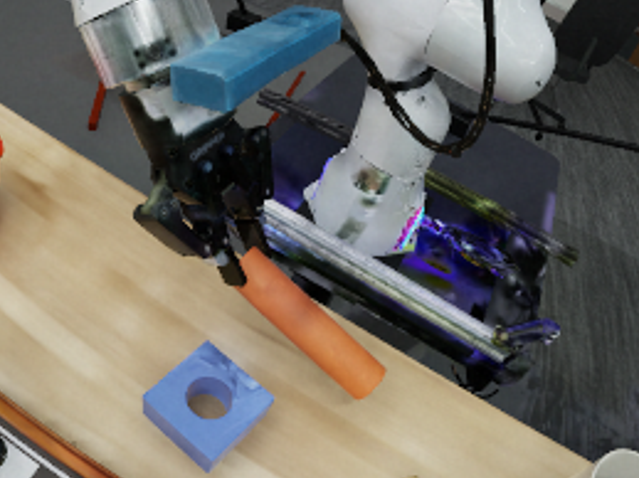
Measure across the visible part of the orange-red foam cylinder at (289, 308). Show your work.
True size ≈ 14.8 cm
Edges: (239, 262), (374, 388)
Size in pixels = √((374 - 239)² + (388 - 262)²) = 185 px
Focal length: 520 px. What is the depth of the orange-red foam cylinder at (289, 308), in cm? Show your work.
Distance from the camera = focal length · true size / size in pixels = 520 · 14.8 / 185 = 41.6 cm
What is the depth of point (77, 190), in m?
0.545
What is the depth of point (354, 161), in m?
0.658
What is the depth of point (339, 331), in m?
0.412
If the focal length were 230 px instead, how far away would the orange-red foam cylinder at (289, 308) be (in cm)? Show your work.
Distance from the camera = focal length · true size / size in pixels = 230 · 14.8 / 185 = 18.4 cm
